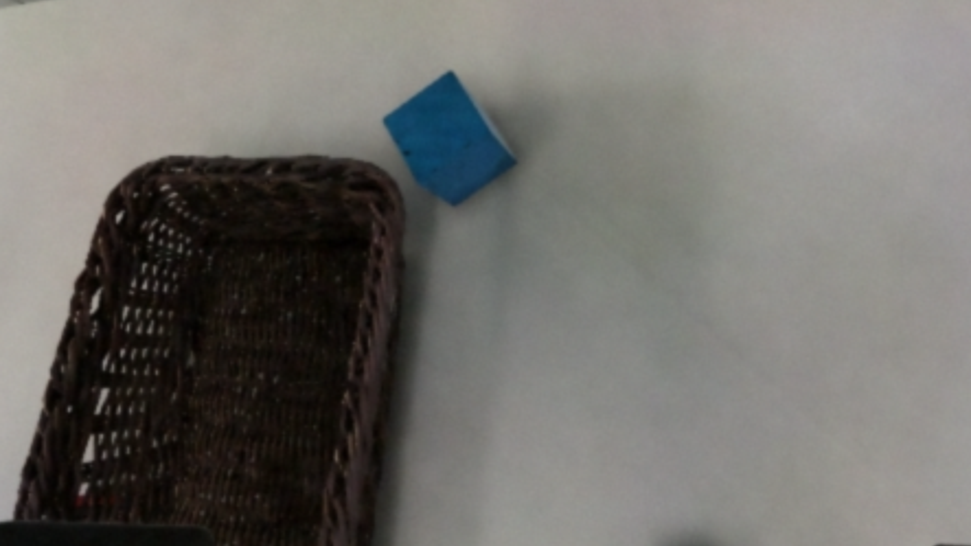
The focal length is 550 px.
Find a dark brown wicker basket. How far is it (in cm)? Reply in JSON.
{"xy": [211, 415], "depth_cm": 34.1}
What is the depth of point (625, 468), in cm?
28.9
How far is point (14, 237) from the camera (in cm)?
43.7
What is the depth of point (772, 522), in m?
0.267
